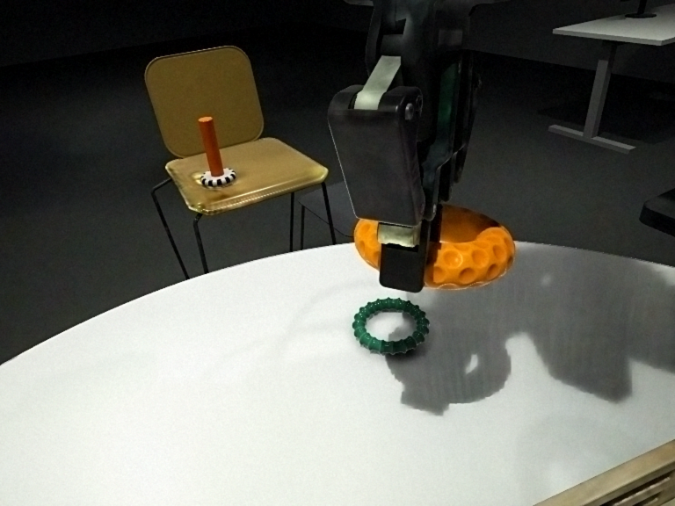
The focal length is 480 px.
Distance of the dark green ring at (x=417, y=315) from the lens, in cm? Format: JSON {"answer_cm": 40.1}
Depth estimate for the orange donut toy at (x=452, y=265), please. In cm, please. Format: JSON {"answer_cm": 22.8}
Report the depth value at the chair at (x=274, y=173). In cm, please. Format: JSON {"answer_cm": 147.8}
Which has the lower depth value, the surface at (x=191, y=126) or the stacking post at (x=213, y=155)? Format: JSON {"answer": "stacking post at (x=213, y=155)"}
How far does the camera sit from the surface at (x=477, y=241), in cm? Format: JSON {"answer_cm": 24.2}
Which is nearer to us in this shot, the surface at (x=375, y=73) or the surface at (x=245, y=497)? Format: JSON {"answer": "surface at (x=375, y=73)"}
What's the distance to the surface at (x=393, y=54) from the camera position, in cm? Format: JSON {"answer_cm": 17.2}
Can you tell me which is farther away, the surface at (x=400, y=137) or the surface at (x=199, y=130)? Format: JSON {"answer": "surface at (x=199, y=130)"}
